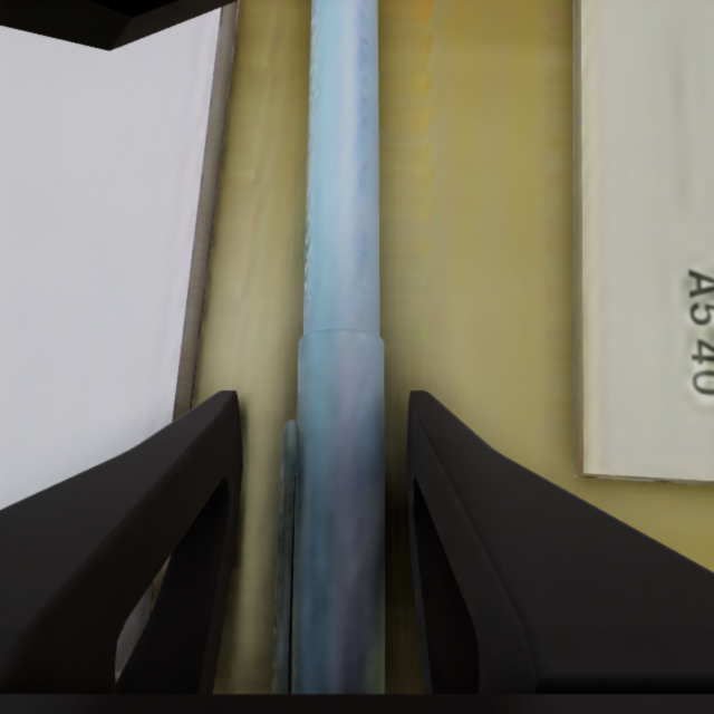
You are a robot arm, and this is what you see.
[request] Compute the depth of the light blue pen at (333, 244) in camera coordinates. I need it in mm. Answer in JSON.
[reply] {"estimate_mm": 129}
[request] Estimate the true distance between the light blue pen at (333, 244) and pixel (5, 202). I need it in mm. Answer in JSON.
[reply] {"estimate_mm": 52}
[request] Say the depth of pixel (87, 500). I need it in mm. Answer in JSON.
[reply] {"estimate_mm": 78}
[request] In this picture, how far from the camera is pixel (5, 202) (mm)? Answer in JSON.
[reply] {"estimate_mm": 128}
